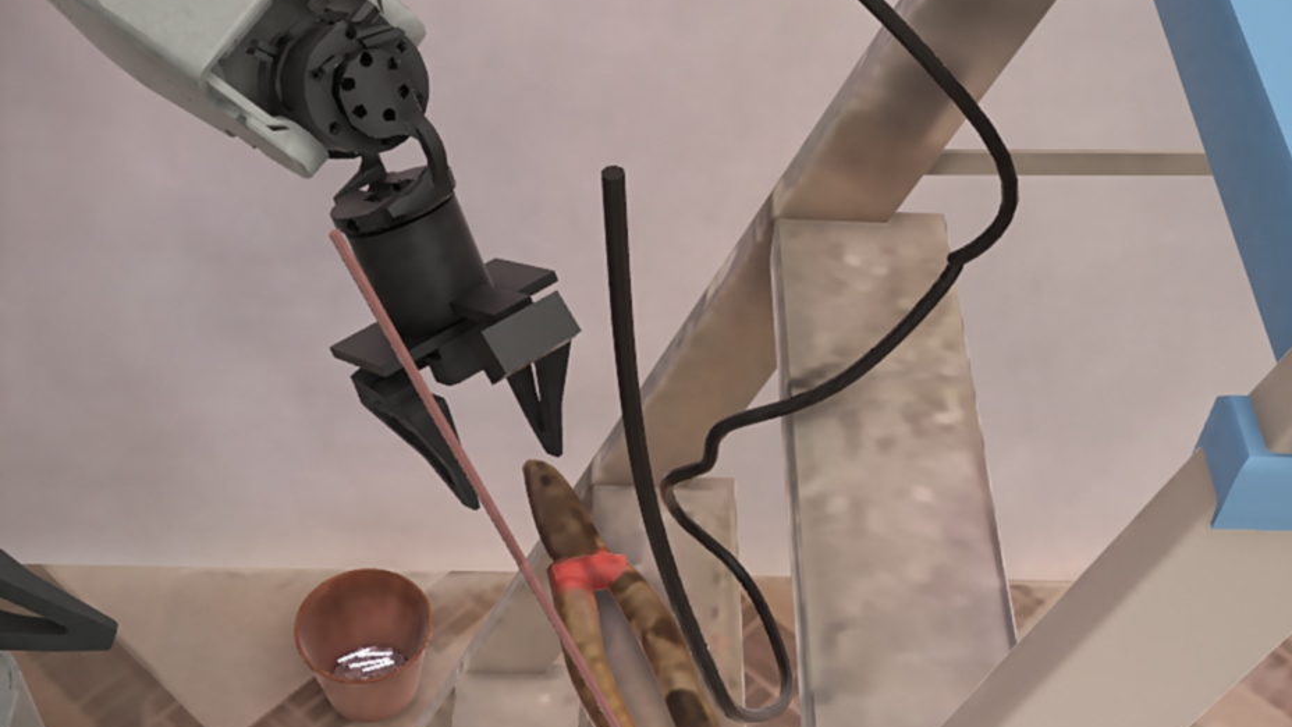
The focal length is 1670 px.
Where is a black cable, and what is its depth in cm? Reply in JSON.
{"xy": [755, 716], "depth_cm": 67.4}
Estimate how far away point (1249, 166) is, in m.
0.44
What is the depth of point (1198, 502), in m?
0.43
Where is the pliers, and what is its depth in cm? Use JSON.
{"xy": [579, 541], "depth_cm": 90.7}
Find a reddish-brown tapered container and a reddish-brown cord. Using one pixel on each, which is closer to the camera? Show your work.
Reddish-brown tapered container: pixel (358, 603), depth ≈ 160.2 cm
Reddish-brown cord: pixel (584, 669), depth ≈ 49.6 cm
Depths: 49.6 < 160.2
Closer: reddish-brown cord
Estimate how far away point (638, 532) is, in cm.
93.6
